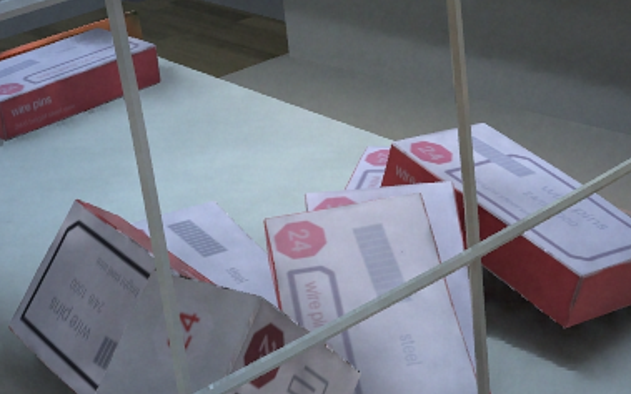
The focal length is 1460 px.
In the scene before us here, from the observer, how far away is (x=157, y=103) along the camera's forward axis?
1.682 feet

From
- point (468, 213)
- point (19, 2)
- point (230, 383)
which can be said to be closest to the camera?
point (19, 2)

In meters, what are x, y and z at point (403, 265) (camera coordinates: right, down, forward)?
(0.019, 0.014, 0.308)

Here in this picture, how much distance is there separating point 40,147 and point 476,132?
0.546 feet

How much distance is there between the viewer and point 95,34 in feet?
1.779

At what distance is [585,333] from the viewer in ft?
1.141

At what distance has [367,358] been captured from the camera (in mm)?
290

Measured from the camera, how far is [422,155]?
1.208ft

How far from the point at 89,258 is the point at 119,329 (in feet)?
0.087

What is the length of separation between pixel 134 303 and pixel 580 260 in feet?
0.335

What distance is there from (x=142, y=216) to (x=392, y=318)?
0.486 ft

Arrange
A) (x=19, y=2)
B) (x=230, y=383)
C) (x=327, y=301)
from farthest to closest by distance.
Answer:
(x=327, y=301)
(x=230, y=383)
(x=19, y=2)

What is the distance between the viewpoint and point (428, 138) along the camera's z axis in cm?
37.7

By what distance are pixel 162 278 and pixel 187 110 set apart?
0.970ft

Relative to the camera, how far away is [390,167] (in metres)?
0.373

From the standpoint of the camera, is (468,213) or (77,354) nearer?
(468,213)

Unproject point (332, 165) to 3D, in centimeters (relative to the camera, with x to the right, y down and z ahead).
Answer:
(0.5, -1.0, 45.1)

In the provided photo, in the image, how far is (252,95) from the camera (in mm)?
512

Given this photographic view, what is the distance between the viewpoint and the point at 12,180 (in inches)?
18.18

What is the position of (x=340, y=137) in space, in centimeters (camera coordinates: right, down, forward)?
(0.8, -1.9, 47.1)

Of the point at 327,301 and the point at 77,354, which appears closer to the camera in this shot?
the point at 327,301

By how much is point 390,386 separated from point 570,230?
84 millimetres
